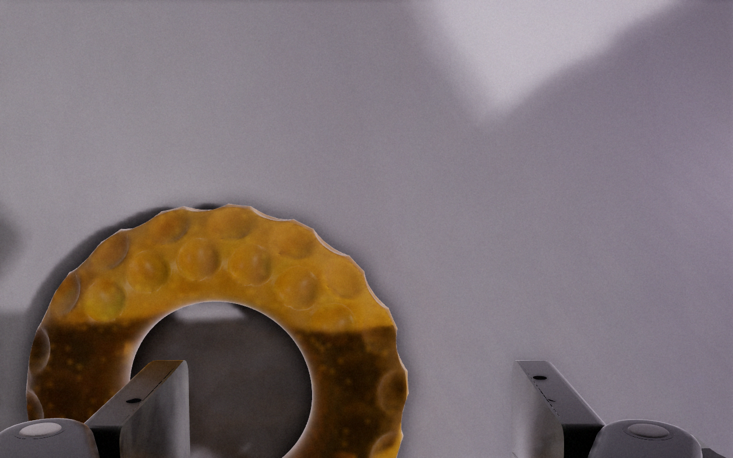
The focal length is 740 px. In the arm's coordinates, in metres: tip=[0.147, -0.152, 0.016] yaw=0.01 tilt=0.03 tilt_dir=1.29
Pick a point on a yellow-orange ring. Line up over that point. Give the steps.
Yellow-orange ring: at (359, 370)
Where the gripper would land: (353, 373)
Error right in the picture ≈ 0.001 m
Error up in the picture ≈ 0.001 m
Picture right, in the arm's axes = (cos(yaw), sin(yaw)) = (cos(0.01), sin(0.01)) = (1.000, 0.010)
Picture up, in the arm's axes = (-sin(yaw), cos(yaw)) = (-0.010, 1.000)
Move = error right × picture right + error up × picture up = 0.001 × (1.000, 0.010) + 0.001 × (-0.010, 1.000) = (0.001, 0.001) m
New position = tip + move = (0.147, -0.152) + (0.001, 0.001) = (0.148, -0.151) m
Length of the move = √(0.001² + 0.001²) = 0.001 m
Lined up to begin with (within 0.02 m)? 0.001 < 0.02, so yes
